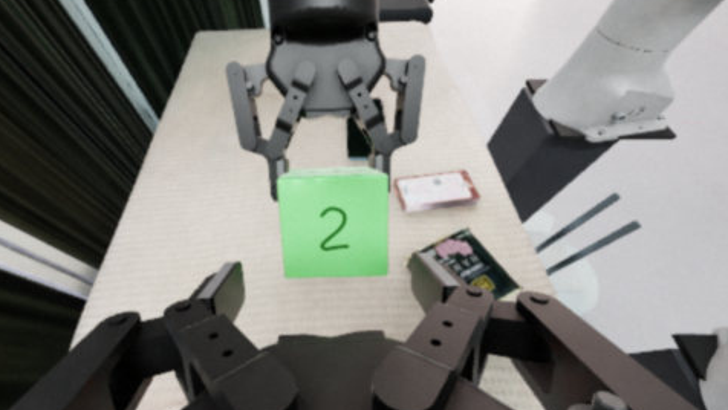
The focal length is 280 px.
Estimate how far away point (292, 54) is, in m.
0.193
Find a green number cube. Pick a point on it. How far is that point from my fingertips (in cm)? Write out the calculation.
Where the fingertips would meet: at (327, 271), depth ≈ 15.0 cm
Green number cube: at (349, 221), depth ≈ 18.3 cm
Forward = object depth - fingertip depth = 18.3 - 15.0 = 3.3 cm
Right of the fingertips ≈ 1.4 cm
Down from the fingertips ≈ -2.4 cm
Distance = √(forward² + right² + down²) = √(3.3² + 1.4² + (-2.4)²) = 4.3 cm
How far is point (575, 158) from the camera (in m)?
0.581
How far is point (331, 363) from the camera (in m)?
0.071
